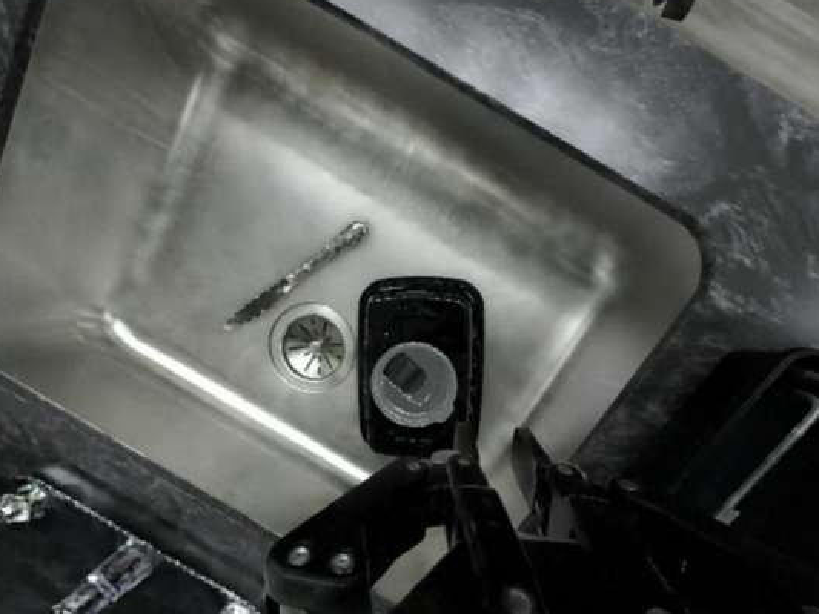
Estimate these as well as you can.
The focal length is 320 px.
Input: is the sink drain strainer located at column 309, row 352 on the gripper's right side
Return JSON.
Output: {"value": false}
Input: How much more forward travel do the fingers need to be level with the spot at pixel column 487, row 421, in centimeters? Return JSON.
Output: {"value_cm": 22.8}
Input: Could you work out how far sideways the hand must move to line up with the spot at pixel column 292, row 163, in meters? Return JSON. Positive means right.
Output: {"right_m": -0.196}
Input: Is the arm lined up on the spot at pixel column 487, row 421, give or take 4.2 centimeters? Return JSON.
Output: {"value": false}
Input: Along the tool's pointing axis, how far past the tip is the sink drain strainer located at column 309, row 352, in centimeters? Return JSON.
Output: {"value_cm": 25.8}
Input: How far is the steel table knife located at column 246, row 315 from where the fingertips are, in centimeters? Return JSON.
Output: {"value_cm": 35.5}
